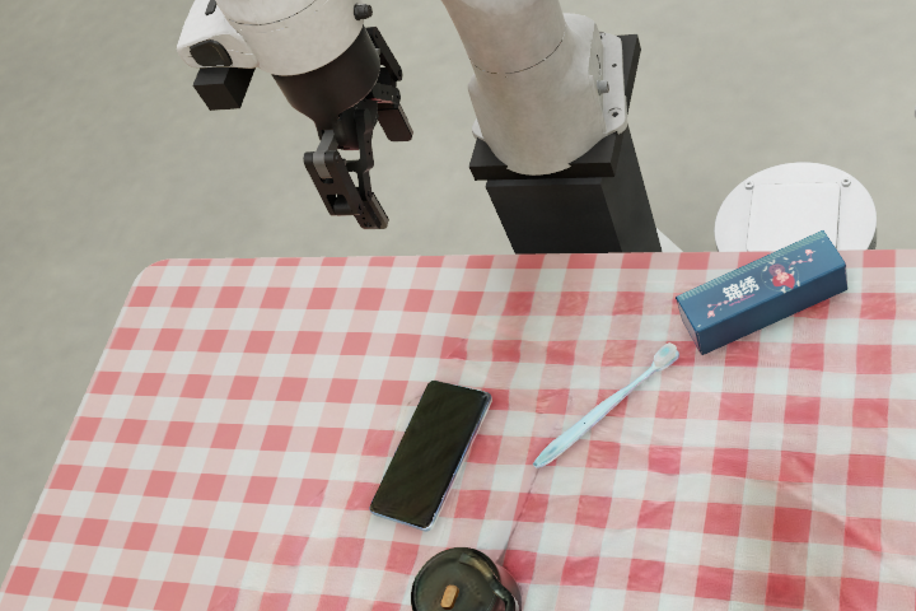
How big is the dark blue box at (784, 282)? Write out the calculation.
Real span ~ 16.3 cm
Opposite edges: (685, 327), (841, 257)
Span in pixels = sqrt((841 - 685)**2 + (327 - 257)**2) = 171 px
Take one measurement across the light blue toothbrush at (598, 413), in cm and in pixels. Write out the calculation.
Real span ~ 18.3 cm
Opposite edges: (535, 468), (676, 347)
Span in pixels = sqrt((676 - 535)**2 + (468 - 347)**2) = 186 px
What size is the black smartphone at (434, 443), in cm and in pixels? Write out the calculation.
Real span ~ 15.7 cm
Opposite edges: (398, 522), (461, 387)
Span in pixels = sqrt((461 - 398)**2 + (522 - 387)**2) = 149 px
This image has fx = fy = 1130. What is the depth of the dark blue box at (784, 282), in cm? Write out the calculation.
Distance from the camera = focal length * real span / span in pixels = 1130 * 16.3 / 171 = 107.7 cm
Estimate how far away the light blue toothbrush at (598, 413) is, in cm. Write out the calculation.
Distance from the camera = focal length * real span / span in pixels = 1130 * 18.3 / 186 = 111.2 cm
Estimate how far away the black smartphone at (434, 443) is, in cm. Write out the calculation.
Distance from the camera = focal length * real span / span in pixels = 1130 * 15.7 / 149 = 119.1 cm
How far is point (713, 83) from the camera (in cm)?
232.2
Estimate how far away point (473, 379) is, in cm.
118.5
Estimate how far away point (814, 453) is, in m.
1.043
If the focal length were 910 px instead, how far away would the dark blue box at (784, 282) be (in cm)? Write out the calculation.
Distance from the camera = focal length * real span / span in pixels = 910 * 16.3 / 171 = 86.7 cm
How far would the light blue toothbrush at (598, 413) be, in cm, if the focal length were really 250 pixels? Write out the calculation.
Distance from the camera = focal length * real span / span in pixels = 250 * 18.3 / 186 = 24.6 cm
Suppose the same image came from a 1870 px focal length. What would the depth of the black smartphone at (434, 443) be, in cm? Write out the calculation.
Distance from the camera = focal length * real span / span in pixels = 1870 * 15.7 / 149 = 197.0 cm
